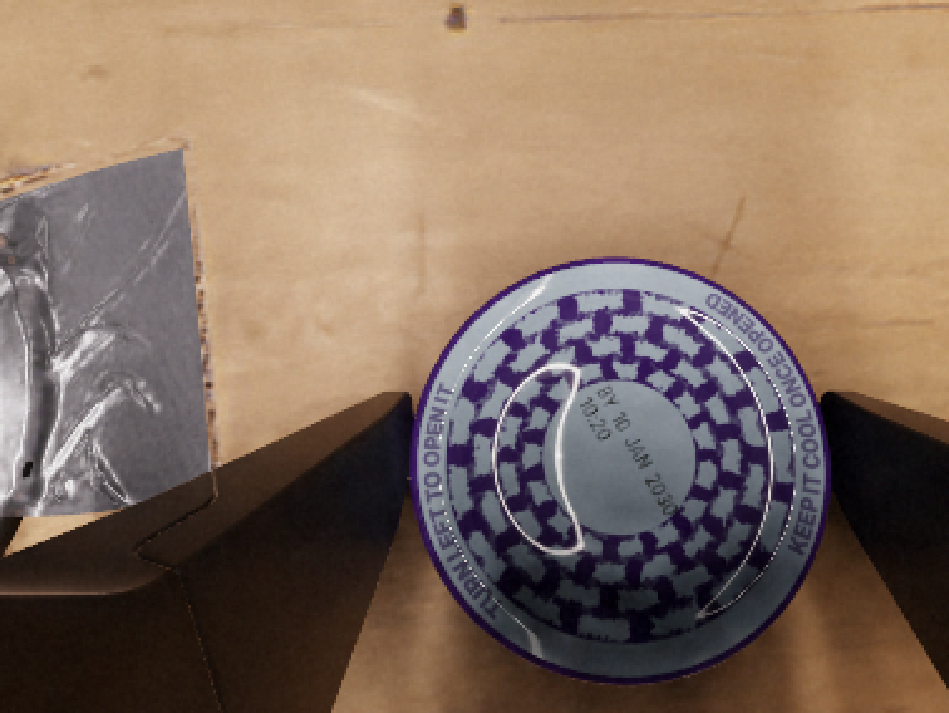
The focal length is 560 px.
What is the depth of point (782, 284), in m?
0.112
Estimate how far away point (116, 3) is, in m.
0.123
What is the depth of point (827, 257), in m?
0.113
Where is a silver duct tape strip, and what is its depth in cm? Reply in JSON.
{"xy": [38, 315], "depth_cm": 10.7}
